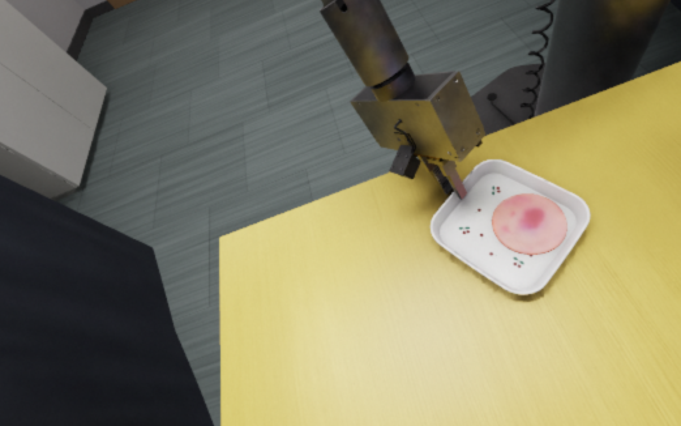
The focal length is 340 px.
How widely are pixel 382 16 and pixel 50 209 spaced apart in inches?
55.94

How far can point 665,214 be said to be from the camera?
34.0 cm

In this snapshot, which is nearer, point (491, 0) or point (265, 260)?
point (265, 260)

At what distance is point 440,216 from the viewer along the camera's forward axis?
16.53 inches

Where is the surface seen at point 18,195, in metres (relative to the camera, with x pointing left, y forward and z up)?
(1.002, 1.203, 0.060)

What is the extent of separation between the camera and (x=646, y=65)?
1.239m

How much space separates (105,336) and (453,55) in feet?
5.953

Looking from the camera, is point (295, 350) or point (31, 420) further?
point (31, 420)

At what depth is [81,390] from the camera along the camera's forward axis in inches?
35.58

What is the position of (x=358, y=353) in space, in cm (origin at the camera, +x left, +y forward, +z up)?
(-2.6, 39.3, -16.2)

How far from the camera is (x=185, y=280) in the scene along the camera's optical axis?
4.995 ft

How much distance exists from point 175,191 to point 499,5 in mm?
1976

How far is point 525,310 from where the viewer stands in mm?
349

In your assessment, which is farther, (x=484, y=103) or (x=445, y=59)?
(x=445, y=59)

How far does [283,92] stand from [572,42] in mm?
1630

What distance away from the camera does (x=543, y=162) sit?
42.1cm

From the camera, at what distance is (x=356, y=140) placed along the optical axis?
158.1 cm
